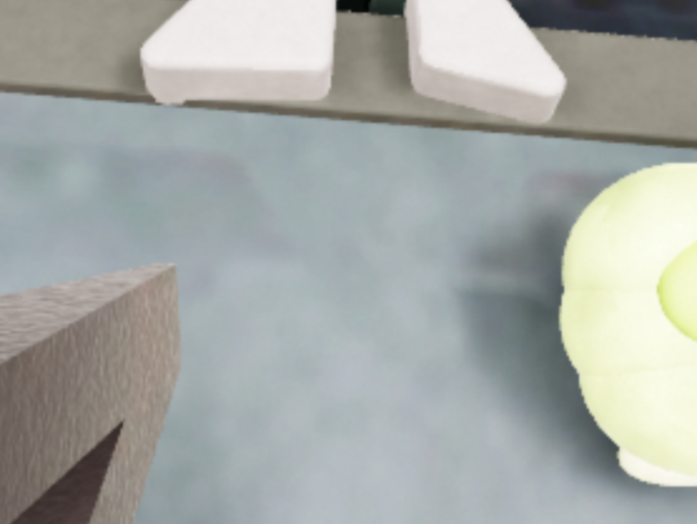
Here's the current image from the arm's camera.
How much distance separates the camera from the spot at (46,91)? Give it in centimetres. 22.4
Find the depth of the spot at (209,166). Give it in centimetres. 22.3
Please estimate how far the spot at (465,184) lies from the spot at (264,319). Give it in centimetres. 4.3
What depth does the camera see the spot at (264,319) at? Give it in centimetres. 21.5
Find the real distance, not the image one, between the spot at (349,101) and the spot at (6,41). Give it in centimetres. 6.2
